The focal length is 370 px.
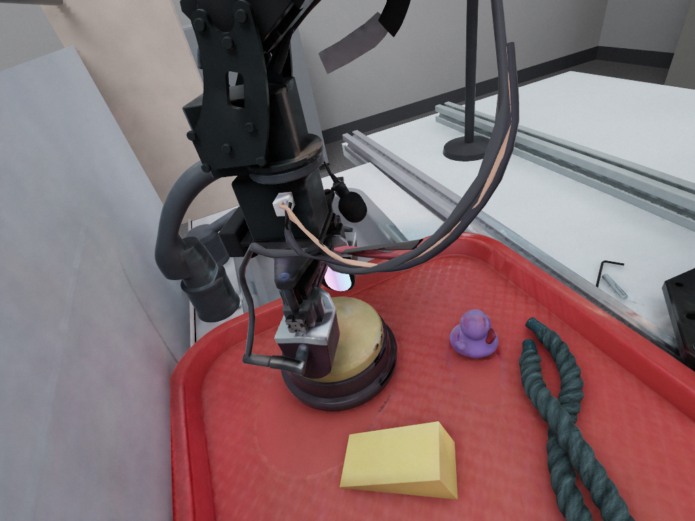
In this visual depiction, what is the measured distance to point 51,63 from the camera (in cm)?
30.0

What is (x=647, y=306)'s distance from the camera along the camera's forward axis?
0.296 metres

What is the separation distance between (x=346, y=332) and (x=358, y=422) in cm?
5.8

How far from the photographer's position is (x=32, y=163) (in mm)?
207

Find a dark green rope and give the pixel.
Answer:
(580,456)

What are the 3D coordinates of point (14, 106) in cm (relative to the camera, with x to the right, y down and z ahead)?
(-19.4, -9.0, 21.3)

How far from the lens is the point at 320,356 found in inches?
7.95

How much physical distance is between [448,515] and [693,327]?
0.620ft

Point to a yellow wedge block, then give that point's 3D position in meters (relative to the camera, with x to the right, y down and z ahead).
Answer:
(408,448), at (0.034, 0.105, 0.205)

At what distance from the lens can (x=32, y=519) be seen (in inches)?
4.69

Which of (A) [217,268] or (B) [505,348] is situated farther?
(A) [217,268]

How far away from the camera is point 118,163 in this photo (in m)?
0.370

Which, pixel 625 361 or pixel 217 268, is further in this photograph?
pixel 217 268

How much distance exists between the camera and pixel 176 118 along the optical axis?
448 mm

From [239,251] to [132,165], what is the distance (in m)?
0.299

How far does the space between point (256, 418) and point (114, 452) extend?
9.6cm

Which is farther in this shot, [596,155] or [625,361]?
[596,155]

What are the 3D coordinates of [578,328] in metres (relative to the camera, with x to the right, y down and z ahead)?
(0.165, 0.049, 0.262)

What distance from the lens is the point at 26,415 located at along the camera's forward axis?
13.3 cm

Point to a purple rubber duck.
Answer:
[480, 332]
